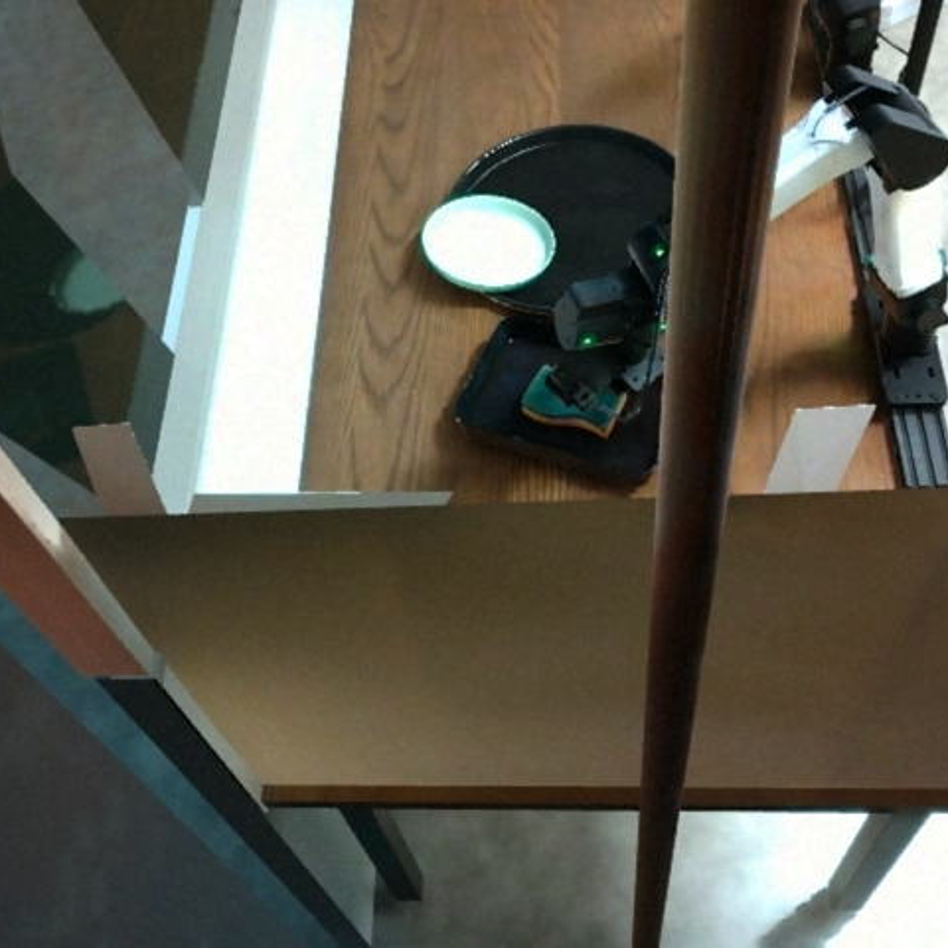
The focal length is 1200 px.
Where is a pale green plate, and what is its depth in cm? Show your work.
Position in the image: (508, 236)
Endpoints: (422, 242), (554, 242)
Apparent span = 554 - 422 = 132 px
Actual span: about 18.7 cm
Depth = focal length * actual span / apparent span = 1200 * 18.7 / 132 = 170.0 cm
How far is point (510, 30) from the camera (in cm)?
198.1
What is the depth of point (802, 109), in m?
1.781
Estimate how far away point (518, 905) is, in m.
1.952
